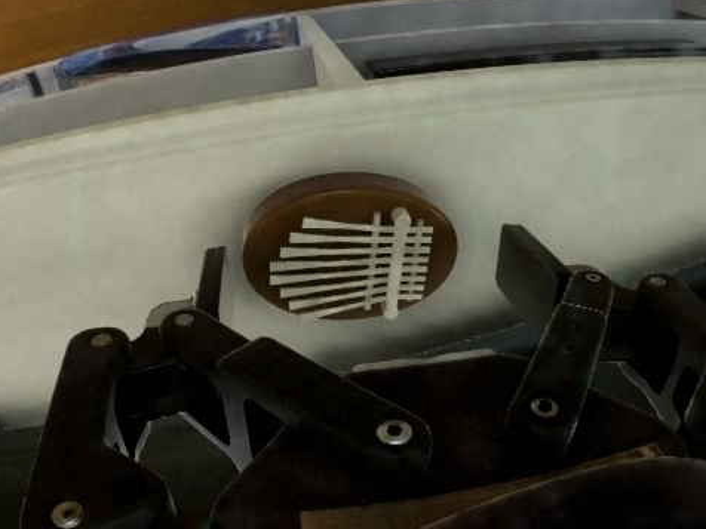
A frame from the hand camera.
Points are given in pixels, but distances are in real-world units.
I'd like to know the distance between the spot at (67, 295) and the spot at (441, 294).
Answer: roughly 0.142 m
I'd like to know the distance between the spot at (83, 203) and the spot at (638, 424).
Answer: roughly 0.168 m
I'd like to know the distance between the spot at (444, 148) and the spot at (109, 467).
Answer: roughly 0.138 m
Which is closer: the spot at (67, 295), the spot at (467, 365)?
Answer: the spot at (467, 365)
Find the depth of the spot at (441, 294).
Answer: roughly 0.204 m
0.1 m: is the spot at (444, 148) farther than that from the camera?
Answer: yes
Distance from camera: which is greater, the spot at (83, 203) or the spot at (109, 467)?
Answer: the spot at (83, 203)
